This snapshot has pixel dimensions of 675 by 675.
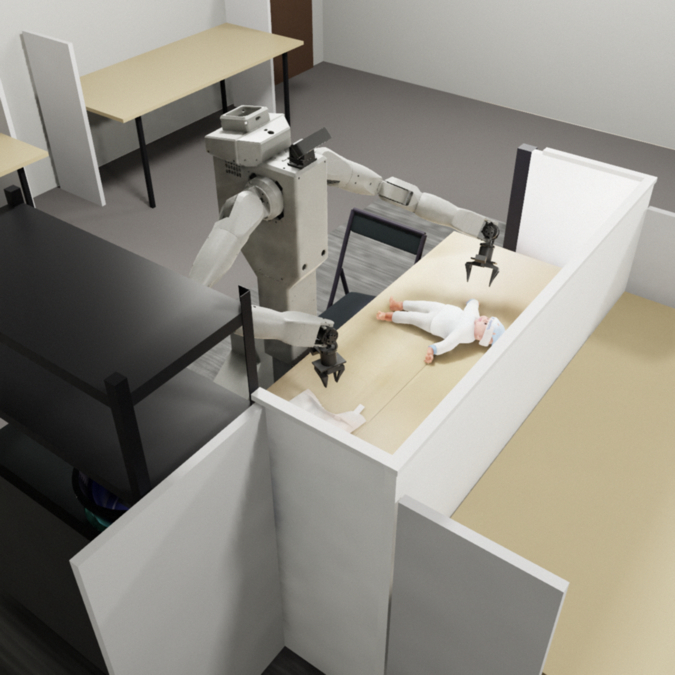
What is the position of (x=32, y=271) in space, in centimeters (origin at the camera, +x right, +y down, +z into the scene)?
(-82.9, -18.0, 214.6)

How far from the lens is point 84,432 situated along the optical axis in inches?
84.80

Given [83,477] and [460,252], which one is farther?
[460,252]

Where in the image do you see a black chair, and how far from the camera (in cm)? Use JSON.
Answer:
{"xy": [352, 300], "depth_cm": 391.8}

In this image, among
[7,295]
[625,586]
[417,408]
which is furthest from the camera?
[417,408]

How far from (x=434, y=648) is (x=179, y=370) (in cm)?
112.7

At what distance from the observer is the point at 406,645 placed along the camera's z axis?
2.373m

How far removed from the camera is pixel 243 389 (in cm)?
341.4

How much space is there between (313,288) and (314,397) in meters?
0.478

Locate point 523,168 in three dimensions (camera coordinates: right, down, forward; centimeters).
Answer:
(81.3, -74.0, 345.3)

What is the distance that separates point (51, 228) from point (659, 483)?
2.080 m

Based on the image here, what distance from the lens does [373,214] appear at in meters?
3.838

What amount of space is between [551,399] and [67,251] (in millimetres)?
1757

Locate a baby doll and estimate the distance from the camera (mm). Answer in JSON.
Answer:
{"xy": [471, 326], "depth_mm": 3110}

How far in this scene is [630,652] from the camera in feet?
6.983

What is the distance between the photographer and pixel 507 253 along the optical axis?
369.0cm

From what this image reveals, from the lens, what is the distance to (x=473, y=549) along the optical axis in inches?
76.06

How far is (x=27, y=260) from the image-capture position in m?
2.187
